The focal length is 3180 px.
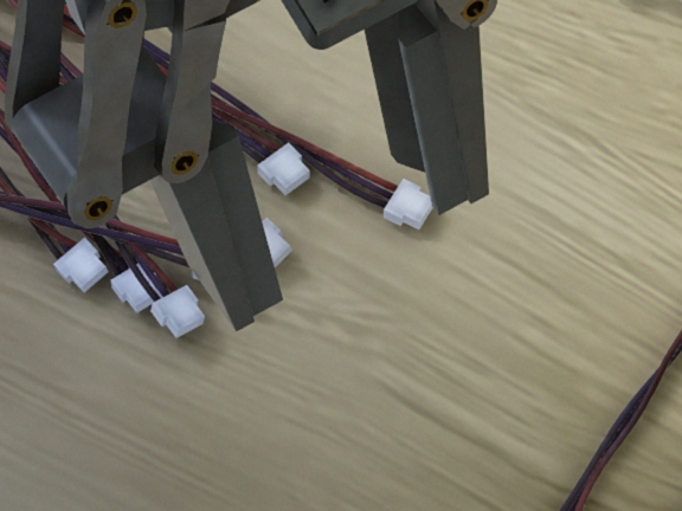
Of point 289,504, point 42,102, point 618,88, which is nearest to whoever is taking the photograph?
point 42,102

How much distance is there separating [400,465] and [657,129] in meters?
0.112

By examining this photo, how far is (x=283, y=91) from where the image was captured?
0.797 m

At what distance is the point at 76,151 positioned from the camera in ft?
2.041

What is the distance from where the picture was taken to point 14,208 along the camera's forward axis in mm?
772

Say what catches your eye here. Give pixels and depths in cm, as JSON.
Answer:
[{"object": "wire assembly", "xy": [405, 199], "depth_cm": 77.6}]

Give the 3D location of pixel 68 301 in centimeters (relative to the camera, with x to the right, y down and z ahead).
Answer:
(-6.6, 1.1, 76.9)

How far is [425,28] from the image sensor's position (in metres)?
0.646

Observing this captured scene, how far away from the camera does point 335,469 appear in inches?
29.41

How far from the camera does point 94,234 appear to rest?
2.535 ft

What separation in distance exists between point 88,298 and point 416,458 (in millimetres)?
90

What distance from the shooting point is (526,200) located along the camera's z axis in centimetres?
78.1

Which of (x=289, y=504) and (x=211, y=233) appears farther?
(x=289, y=504)

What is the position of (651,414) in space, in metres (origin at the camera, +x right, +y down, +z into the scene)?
(0.073, 0.038, 0.753)

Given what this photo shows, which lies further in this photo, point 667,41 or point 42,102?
point 667,41

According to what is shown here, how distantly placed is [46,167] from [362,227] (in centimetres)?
16.7

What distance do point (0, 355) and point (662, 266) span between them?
6.34 inches

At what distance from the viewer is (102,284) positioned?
2.530 feet
